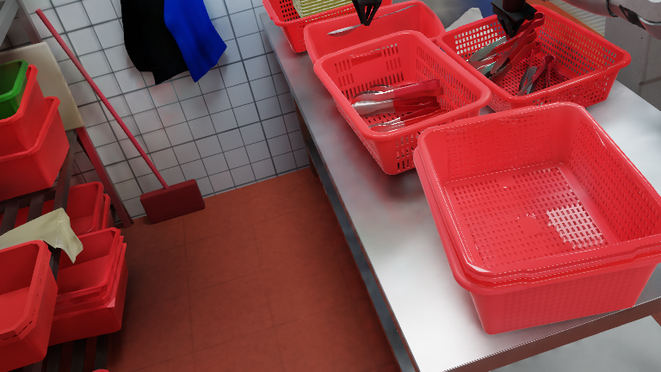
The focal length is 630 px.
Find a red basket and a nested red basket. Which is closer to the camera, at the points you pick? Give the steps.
Red basket: at (386, 147), depth ≈ 143.4 cm
Nested red basket: at (567, 128), depth ≈ 127.5 cm
Comparison: 127.5 < 143.4
Answer: nested red basket
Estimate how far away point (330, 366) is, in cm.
208.4
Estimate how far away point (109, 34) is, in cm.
241.2
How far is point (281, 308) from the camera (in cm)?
232.3
